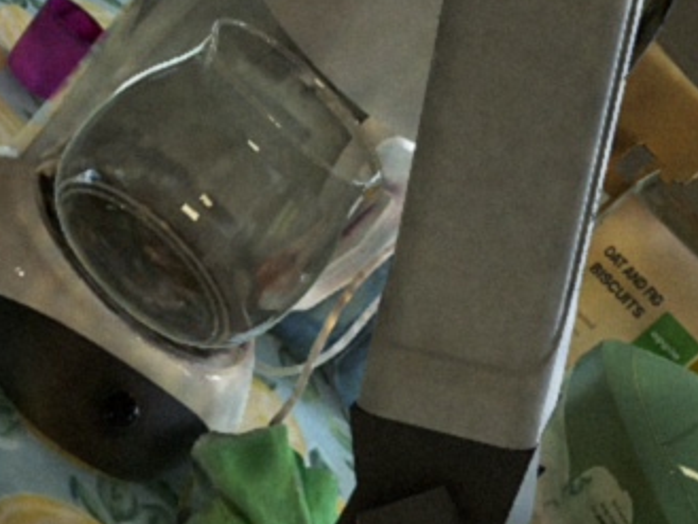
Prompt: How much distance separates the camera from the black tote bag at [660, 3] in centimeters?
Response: roughly 181.3 cm

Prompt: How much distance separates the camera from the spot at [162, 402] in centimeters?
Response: roughly 94.9 cm

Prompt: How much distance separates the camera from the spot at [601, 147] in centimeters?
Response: roughly 55.9 cm

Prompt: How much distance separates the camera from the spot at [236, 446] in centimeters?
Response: roughly 94.5 cm

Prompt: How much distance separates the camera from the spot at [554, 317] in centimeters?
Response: roughly 56.2 cm

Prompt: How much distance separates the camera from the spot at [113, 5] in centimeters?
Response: roughly 144.7 cm

